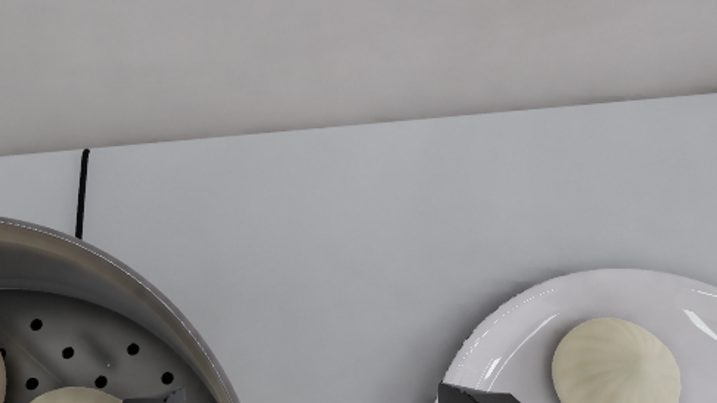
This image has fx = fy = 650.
How far must you still advance to be level with the cream baozi at pixel 617,353?
19.7cm
The cream baozi at pixel 617,353, relative to the gripper: left side or right side?
right
